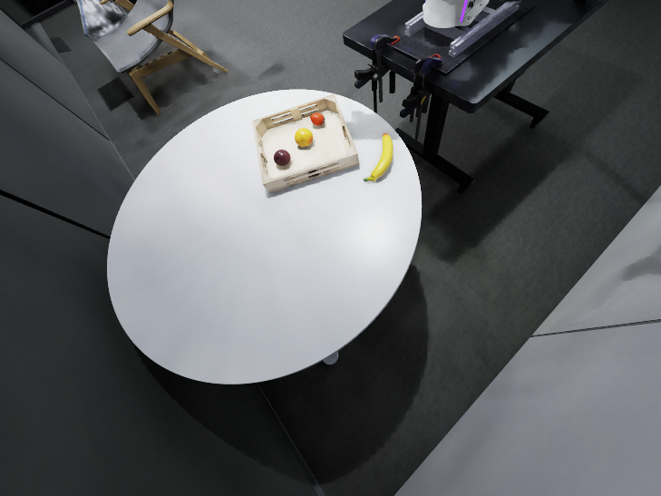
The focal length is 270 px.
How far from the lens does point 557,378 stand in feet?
2.535

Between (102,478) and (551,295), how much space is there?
1651 millimetres

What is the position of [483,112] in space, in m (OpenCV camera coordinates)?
(1.053, -0.920, 1.649)

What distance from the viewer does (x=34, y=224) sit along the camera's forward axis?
2.993 ft

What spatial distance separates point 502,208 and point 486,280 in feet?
1.432

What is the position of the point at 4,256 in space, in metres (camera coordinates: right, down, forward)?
(-0.819, 0.009, 0.757)

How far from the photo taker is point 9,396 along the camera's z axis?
577 millimetres

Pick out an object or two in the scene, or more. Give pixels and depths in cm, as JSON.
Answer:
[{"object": "wooden tray", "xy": [337, 147], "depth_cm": 85.7}]

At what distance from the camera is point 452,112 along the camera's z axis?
5.587ft

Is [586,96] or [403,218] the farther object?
[586,96]

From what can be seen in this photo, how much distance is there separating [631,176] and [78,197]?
2.754 meters

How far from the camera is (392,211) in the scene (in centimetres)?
74.4

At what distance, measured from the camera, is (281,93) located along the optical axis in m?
1.013

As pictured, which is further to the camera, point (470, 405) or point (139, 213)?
point (470, 405)

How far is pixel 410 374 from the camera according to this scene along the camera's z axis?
49.68 inches

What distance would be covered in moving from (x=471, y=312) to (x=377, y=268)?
0.856 metres

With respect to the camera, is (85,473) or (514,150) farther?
(514,150)

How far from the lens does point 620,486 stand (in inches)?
16.44
